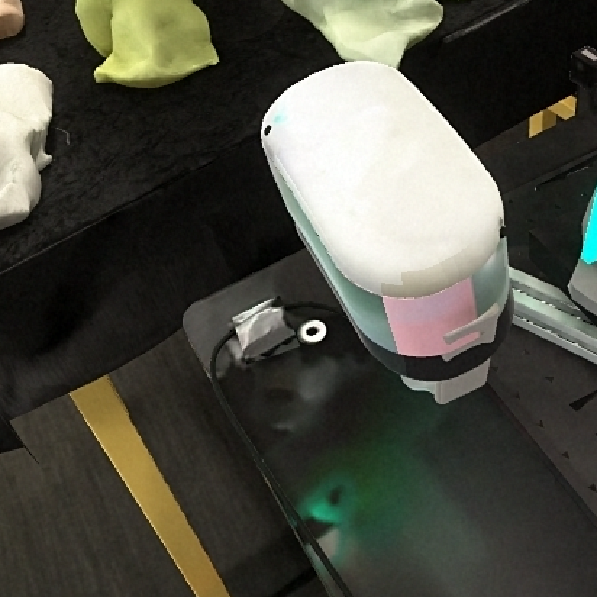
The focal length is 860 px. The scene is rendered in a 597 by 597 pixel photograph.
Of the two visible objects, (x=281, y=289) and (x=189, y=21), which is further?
(x=189, y=21)

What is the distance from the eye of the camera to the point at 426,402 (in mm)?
586

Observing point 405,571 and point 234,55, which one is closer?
point 405,571

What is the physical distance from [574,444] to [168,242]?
0.38 m

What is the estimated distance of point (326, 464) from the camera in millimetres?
568

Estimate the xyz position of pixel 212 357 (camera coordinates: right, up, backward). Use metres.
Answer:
(-0.063, -0.043, -0.634)

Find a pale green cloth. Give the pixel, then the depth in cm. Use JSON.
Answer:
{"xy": [367, 9], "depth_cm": 79.9}

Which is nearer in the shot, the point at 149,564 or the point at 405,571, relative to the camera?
the point at 405,571

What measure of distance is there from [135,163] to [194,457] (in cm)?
94.9

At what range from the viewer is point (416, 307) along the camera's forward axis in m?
0.40

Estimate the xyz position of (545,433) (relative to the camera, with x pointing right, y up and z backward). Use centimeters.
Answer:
(15.3, -8.3, -54.3)

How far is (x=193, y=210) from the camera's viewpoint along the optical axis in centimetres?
74.6

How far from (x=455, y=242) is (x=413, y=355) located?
0.07 m

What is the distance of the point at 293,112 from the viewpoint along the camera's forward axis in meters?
0.46

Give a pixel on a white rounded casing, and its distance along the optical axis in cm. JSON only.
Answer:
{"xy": [378, 176], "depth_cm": 41.2}

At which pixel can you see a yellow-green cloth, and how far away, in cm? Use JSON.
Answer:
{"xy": [138, 7], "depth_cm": 80.5}

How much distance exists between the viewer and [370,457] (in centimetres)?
56.6

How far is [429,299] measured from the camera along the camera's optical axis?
399 millimetres

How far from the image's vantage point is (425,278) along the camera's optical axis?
39.1 centimetres

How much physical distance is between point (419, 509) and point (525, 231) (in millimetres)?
234
